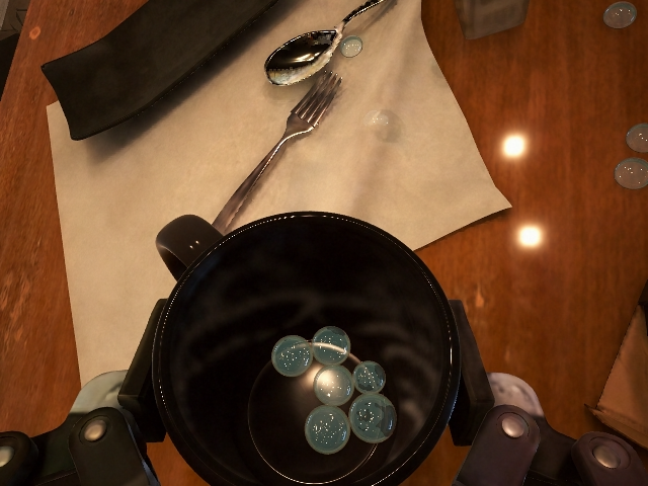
how far left-right is the silver fork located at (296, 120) relative to the hand
Give it in cm. Just the number. Use signs: + is right.
=> -1.7
What's the camera's distance to the silver spoon located at (315, 53)? Give it in cm. Just the number.
=> 33.7
How far should the end effector advance along its axis to be level with the black tray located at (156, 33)? Give it in cm. Just the number.
=> 31.2
